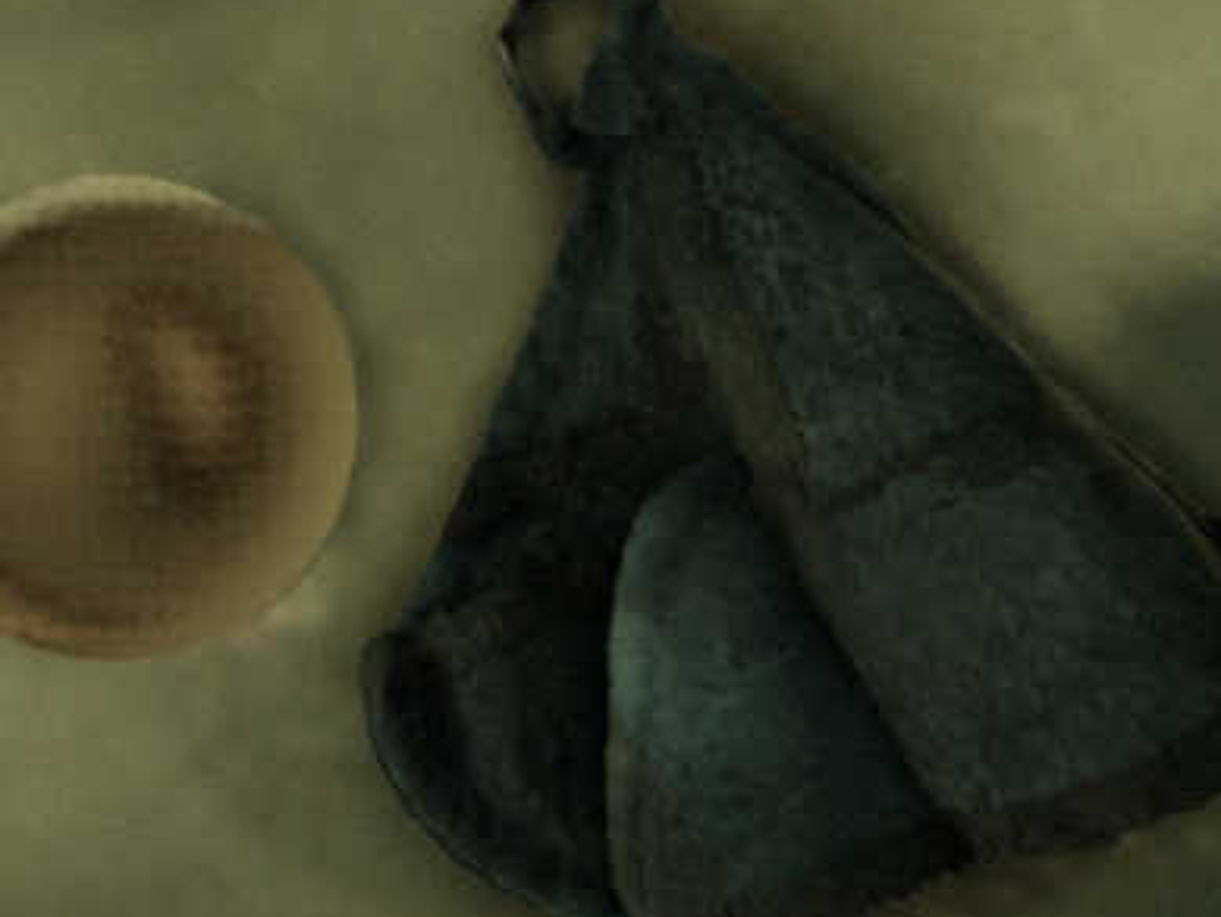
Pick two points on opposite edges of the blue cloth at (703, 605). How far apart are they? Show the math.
Physical size ≈ 16.3 cm
Opposite edges: (463, 866), (982, 304)
Size in pixels = √((982 − 463)² + (866 − 304)²) = 765 px
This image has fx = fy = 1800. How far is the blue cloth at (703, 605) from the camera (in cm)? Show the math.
Depth = focal length × physical size / size in pixels = 1800 × 16.3 / 765 = 38.4 cm
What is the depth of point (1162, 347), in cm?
40.8
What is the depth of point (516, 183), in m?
0.410
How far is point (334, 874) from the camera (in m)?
0.407
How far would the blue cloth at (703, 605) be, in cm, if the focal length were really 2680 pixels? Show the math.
Depth = focal length × physical size / size in pixels = 2680 × 16.3 / 765 = 57.1 cm
